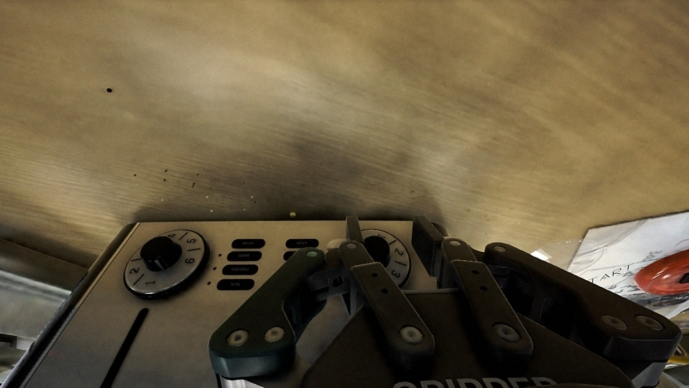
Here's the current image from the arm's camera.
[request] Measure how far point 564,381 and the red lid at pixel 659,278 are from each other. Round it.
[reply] 36cm
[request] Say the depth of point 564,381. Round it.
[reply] 6cm
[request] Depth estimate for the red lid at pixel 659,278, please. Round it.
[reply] 28cm
